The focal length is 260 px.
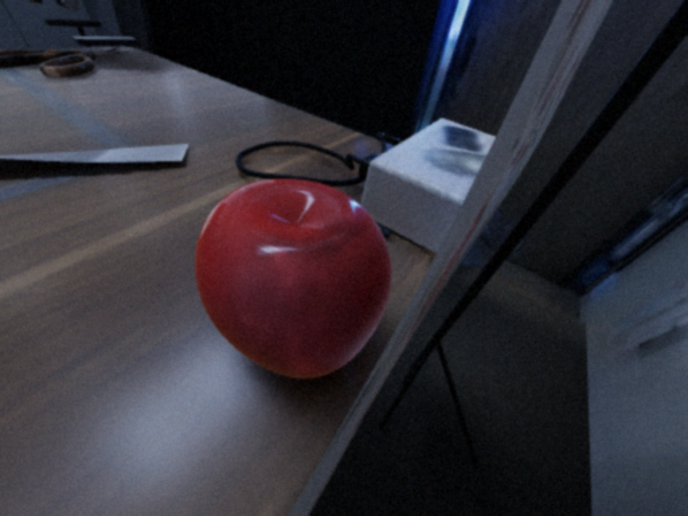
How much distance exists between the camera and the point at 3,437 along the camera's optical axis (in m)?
0.09

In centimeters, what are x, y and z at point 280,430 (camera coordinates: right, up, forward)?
(-2.5, -6.8, 10.1)

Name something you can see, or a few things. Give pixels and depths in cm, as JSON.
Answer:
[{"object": "scissors", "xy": [50, 63], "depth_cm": 35.1}, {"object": "red round fruit", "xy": [290, 238], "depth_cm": 7.4}]

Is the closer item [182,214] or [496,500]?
[182,214]

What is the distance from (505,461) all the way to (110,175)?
1.19 m

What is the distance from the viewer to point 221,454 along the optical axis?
3.71 inches

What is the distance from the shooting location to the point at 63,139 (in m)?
0.24

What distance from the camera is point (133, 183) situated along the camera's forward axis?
0.667ft

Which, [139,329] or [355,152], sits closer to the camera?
[139,329]

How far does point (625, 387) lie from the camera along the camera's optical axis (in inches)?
34.77

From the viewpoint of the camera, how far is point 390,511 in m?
0.72

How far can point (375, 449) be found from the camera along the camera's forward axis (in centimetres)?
81.7

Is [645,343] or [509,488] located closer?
[509,488]

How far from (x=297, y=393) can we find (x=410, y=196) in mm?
129

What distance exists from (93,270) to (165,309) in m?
0.05

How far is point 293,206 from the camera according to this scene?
0.294ft

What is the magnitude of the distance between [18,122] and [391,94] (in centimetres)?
142.9

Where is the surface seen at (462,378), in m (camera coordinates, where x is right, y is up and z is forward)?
(0.464, -0.470, 1.007)
